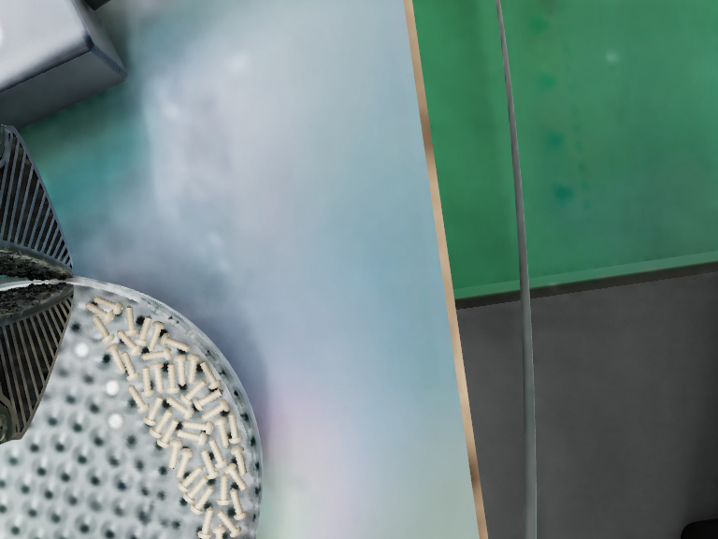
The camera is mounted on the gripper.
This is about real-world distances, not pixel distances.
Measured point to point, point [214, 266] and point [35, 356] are 6.7 cm apart.
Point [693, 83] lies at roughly 96.9 cm from the camera.
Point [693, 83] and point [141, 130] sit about 90.7 cm from each other.
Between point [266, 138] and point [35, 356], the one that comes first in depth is point [35, 356].
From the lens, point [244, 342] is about 22.6 cm away.
